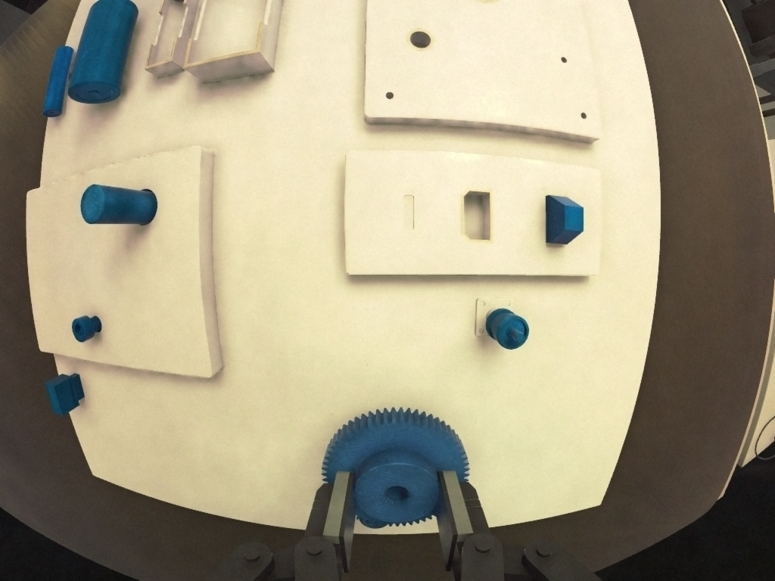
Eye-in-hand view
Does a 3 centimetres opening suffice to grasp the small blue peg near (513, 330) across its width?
Yes.
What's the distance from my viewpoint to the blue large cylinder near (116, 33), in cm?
10.4
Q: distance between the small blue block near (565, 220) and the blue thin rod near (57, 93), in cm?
29.6
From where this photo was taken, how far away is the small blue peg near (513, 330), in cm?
12.2
